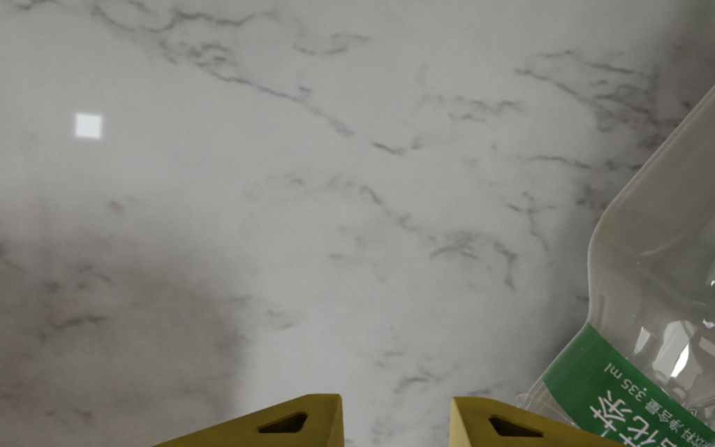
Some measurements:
Relative to the camera, point x=50, y=255 sits at a depth of 18.4 cm.
The image puts point x=8, y=297 at a depth of 18.7 cm.
The straight-line distance between point x=283, y=38 and point x=553, y=93 is 7.4 cm.
From where the picture was taken, point x=283, y=38 is about 17.3 cm away.
Point x=553, y=93 is at a depth of 17.5 cm.
The Euclidean distance from point x=50, y=255 to point x=8, y=297 measures 1.8 cm.
